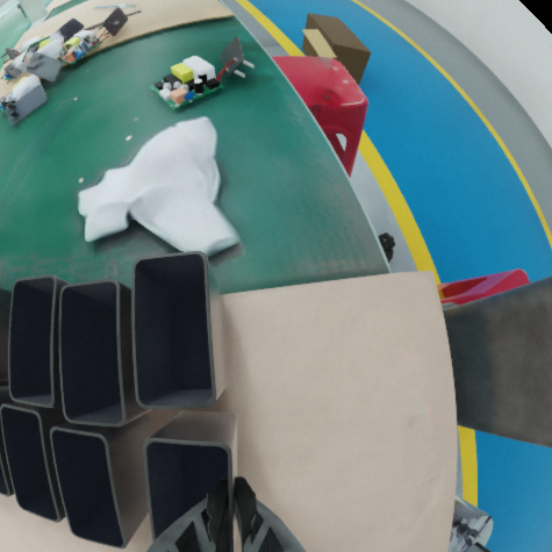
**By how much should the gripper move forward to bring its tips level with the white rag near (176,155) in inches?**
about 2.9 inches

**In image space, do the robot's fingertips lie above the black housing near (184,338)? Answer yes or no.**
no

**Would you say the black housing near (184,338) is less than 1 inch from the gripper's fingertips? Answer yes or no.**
no

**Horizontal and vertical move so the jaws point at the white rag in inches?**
left by 1.4 inches / up by 5.8 inches

